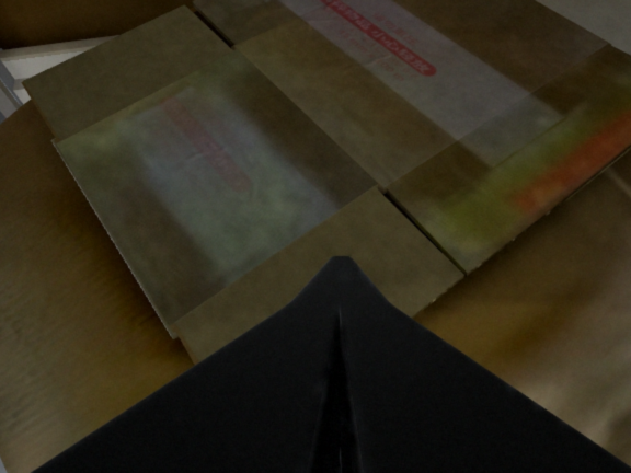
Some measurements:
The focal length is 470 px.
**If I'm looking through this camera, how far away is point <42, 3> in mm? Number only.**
370

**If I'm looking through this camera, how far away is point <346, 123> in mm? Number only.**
189

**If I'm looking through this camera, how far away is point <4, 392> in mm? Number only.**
156

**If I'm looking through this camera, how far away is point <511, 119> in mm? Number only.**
185

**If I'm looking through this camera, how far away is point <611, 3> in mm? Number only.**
393

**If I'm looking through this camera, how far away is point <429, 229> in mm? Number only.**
159

